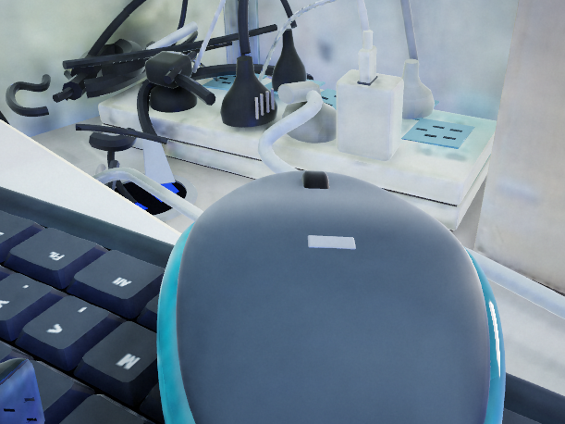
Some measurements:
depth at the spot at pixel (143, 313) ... 5.6in
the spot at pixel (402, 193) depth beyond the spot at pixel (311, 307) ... 9.6in
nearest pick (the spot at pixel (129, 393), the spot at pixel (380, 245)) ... the spot at pixel (380, 245)
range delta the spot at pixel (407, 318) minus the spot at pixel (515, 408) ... -1.5in
